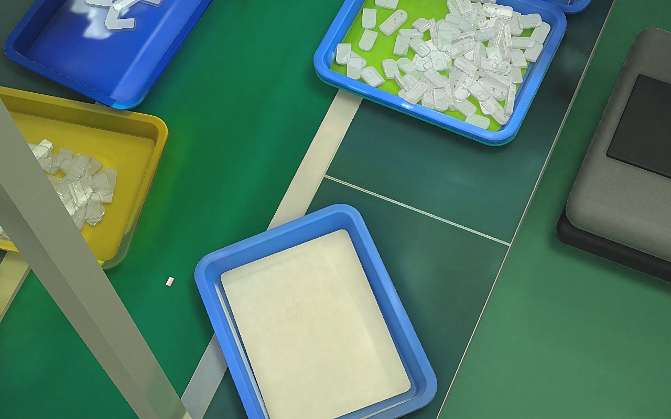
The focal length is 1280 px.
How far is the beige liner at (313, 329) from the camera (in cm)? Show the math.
Real size ≈ 26.2 cm
Edges: (284, 249), (345, 415)
Size in pixels = √((345 − 284)² + (415 − 249)²) = 177 px
Depth = focal length × real size ÷ size in pixels = 1280 × 26.2 ÷ 177 = 189.5 cm
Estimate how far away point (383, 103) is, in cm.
192.8
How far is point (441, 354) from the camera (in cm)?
178.8
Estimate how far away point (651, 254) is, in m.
2.461
